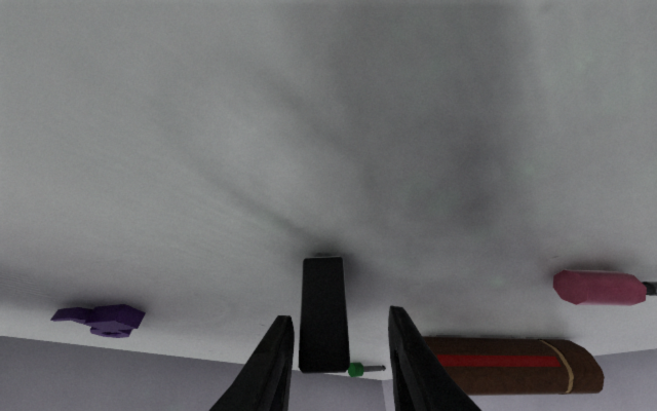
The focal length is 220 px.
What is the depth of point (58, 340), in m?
0.21
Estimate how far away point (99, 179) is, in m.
0.07
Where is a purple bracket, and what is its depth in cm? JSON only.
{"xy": [123, 322], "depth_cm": 14.1}
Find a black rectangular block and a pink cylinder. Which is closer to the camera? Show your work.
Black rectangular block: pixel (322, 302), depth: about 8.8 cm
Pink cylinder: pixel (584, 293), depth: about 11.0 cm
Depths: 8.8 < 11.0
Closer to the camera: black rectangular block
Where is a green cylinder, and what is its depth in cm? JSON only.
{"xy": [358, 369], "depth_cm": 30.5}
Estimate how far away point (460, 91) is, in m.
0.05
